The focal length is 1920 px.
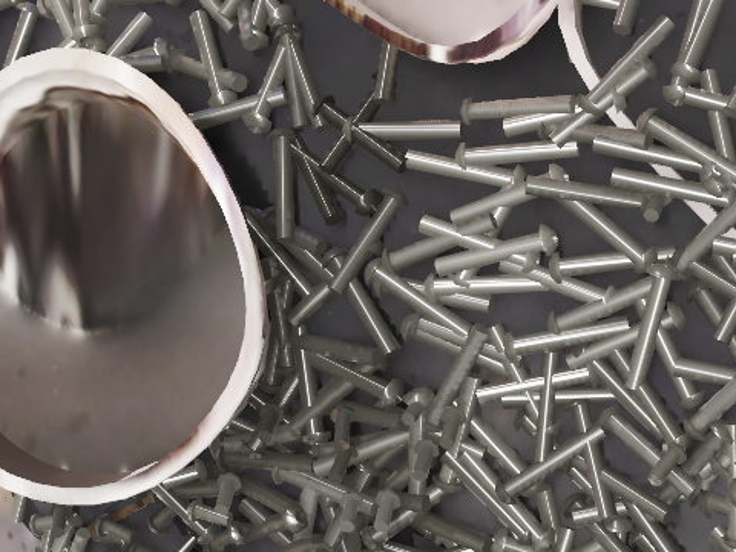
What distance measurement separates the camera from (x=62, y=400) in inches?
39.85

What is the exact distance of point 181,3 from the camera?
108.9 centimetres

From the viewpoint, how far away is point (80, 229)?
3.347 feet

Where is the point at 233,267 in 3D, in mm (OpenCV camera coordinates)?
(-69, -4, 990)

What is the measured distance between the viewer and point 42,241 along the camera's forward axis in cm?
102.8

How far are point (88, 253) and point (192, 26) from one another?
0.142 metres

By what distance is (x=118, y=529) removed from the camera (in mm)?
1081

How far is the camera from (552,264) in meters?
0.963

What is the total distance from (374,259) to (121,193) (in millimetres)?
139

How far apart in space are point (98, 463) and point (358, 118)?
0.739ft

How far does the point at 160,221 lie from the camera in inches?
39.63

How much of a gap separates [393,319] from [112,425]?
0.156m

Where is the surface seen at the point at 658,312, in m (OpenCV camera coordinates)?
(0.143, 0.018, 0.946)

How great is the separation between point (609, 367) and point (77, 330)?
27.7 centimetres

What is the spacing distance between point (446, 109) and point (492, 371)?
0.458 feet

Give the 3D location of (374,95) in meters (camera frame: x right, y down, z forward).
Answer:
(0.004, -0.095, 1.014)

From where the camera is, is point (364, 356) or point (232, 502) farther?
point (232, 502)

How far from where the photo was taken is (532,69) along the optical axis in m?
0.997

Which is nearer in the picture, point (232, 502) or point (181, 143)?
point (181, 143)

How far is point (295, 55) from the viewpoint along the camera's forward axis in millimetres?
1035

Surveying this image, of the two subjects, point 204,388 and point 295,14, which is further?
point 295,14
